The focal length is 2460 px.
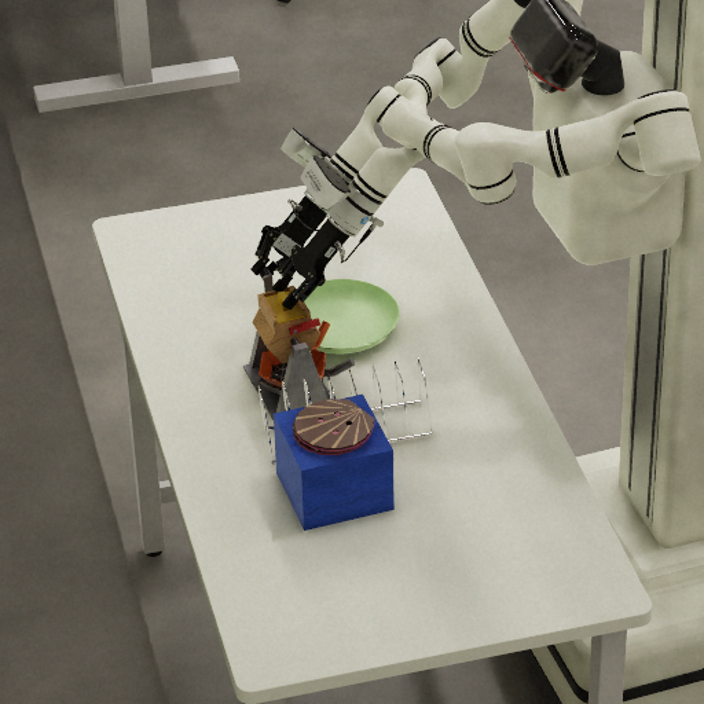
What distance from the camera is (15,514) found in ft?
15.677

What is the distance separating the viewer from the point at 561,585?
349.9 cm

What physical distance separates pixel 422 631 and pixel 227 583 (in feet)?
0.973

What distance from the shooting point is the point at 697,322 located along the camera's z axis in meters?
3.872

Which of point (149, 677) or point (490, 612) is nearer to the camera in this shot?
point (490, 612)

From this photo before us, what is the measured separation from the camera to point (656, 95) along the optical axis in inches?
134.97

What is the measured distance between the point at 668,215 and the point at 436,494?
55.1 cm

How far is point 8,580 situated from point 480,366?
46.67 inches

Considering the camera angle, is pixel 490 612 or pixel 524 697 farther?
pixel 524 697

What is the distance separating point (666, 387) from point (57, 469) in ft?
4.709

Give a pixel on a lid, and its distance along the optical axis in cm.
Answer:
[274,303], 379.0 cm

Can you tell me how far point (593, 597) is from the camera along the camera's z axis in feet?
11.408

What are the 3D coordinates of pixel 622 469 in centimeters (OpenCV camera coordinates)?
(46.8, 20.4, 425.8)

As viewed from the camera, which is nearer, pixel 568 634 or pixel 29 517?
pixel 568 634

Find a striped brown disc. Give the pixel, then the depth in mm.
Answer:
(310, 435), 3573 mm

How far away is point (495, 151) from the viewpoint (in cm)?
345.9

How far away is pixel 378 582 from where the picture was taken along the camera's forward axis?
138.27 inches

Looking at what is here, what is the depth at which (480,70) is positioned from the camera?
394.6cm

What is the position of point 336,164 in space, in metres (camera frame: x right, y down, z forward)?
(-0.025, -0.291, 3.812)
